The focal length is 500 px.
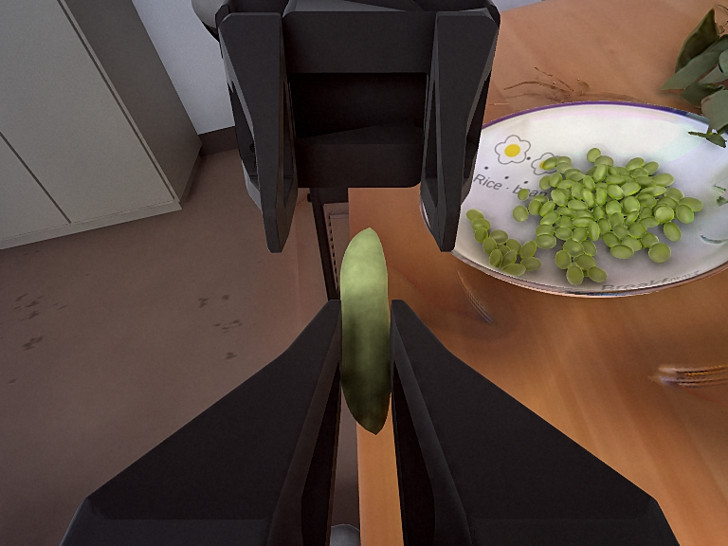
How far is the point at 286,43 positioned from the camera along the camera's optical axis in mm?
171

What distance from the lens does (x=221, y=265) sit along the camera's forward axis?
5.443 ft

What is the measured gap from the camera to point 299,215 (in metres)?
1.768

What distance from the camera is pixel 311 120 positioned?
8.39 inches

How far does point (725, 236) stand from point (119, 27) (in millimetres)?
1938

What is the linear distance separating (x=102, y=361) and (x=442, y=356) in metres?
1.592

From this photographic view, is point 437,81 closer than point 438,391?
No

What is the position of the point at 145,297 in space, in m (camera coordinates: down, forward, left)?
(0.078, 1.629, 0.706)

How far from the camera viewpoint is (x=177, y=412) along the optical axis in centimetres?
126.2

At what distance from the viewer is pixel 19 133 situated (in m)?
1.674

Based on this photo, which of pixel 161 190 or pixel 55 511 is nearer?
pixel 55 511

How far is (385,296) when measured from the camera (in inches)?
5.09

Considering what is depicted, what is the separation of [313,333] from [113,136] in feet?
6.121

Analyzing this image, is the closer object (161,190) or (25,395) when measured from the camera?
(25,395)

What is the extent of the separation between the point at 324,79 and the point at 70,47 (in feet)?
5.464

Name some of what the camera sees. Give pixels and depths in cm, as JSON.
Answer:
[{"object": "green pod", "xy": [374, 329], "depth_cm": 12.3}]

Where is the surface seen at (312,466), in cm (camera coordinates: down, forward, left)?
(3.8, 10.0, 1.0)

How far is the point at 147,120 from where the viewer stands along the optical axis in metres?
1.774
